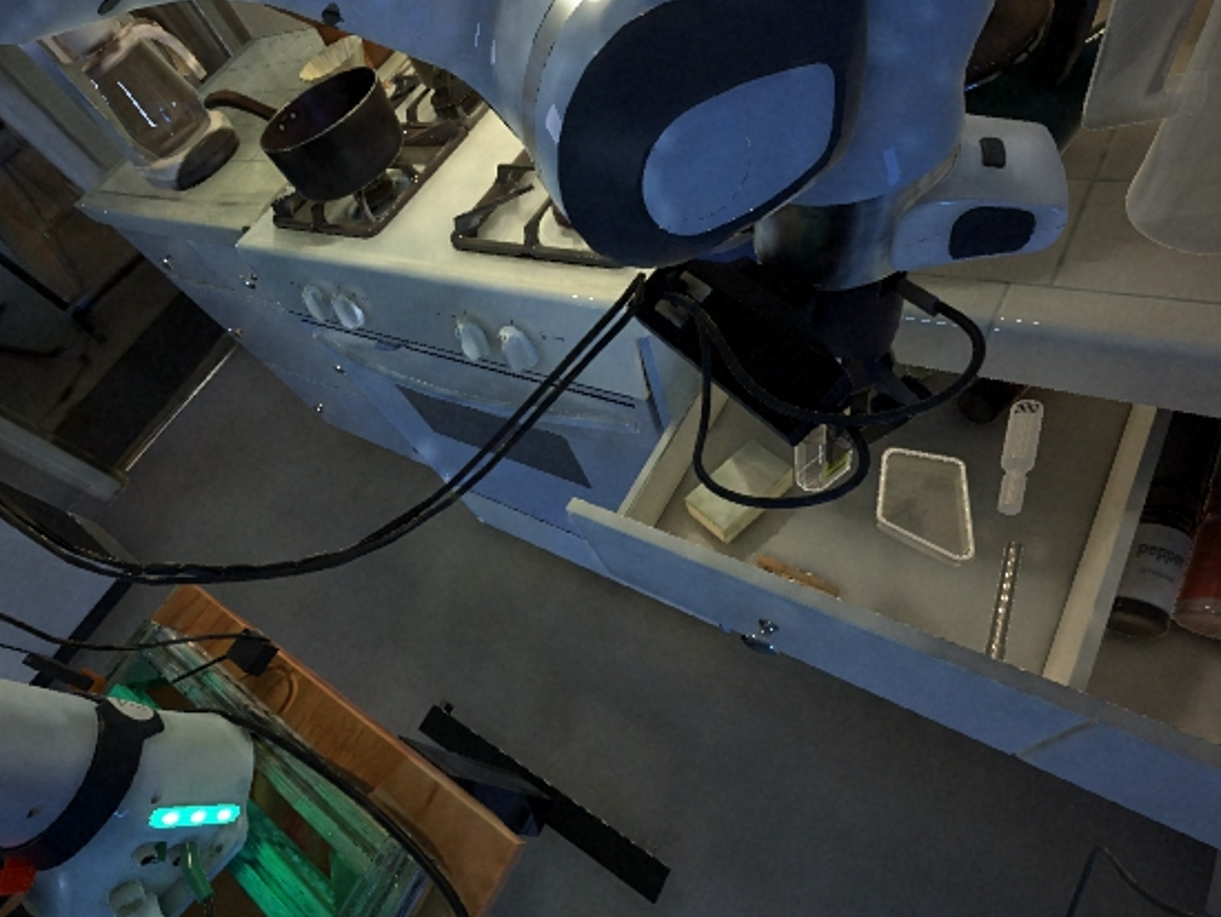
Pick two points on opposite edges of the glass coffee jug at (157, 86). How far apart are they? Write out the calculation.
Actual span ≈ 18.0 cm
Opposite edges: (119, 123), (191, 55)
Span in the image = √((191 − 119)² + (123 − 55)²) = 99 px
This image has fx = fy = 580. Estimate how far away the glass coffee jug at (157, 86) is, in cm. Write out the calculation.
Depth = focal length × actual span / span in the image = 580 × 18.0 / 99 = 105.5 cm
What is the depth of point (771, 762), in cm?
115.9
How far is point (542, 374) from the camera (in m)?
0.701
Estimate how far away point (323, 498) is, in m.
1.997
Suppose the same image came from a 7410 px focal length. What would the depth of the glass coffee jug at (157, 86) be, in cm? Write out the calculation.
Depth = focal length × actual span / span in the image = 7410 × 18.0 / 99 = 1347.3 cm
